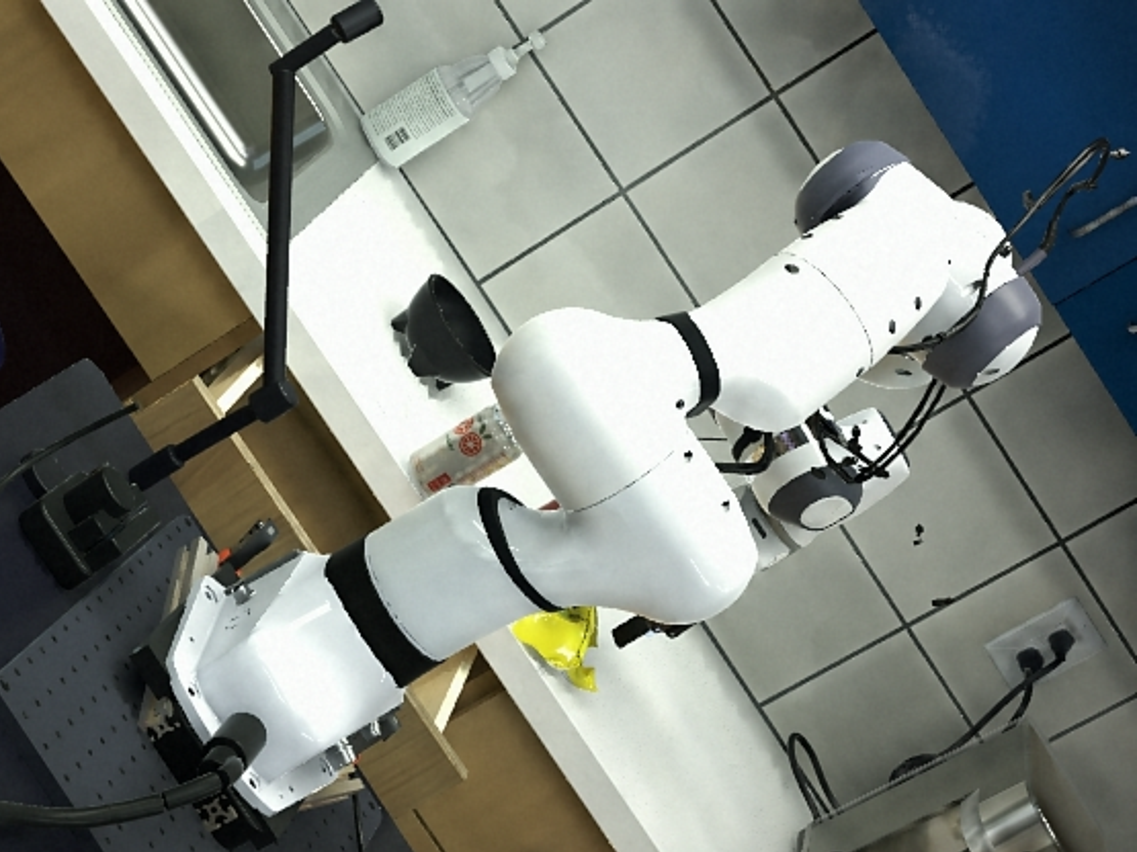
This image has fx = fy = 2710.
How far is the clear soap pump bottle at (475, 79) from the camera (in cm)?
301.7
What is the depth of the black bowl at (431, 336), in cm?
276.3
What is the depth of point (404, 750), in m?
2.399
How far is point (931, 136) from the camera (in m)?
2.995
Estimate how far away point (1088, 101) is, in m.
2.589
